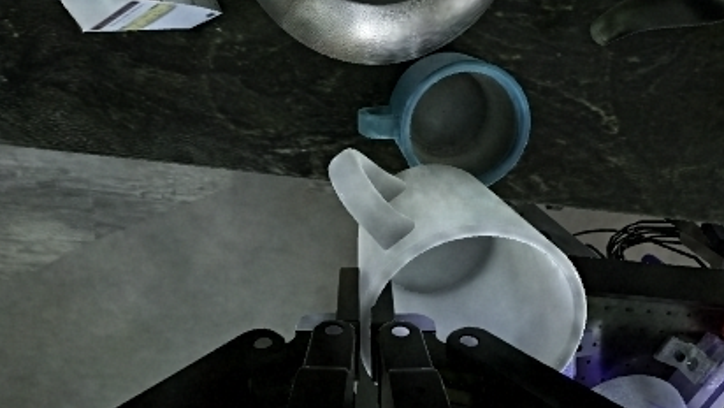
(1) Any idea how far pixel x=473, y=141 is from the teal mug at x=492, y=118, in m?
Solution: 0.026 meters
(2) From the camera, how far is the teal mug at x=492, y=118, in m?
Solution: 0.380 meters
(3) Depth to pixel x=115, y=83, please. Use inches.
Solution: 15.5 inches
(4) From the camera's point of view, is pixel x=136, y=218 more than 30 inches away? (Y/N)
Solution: Y
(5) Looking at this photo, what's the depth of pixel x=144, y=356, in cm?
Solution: 146.8 centimeters
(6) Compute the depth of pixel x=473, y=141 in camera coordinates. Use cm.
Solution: 40.0 centimeters
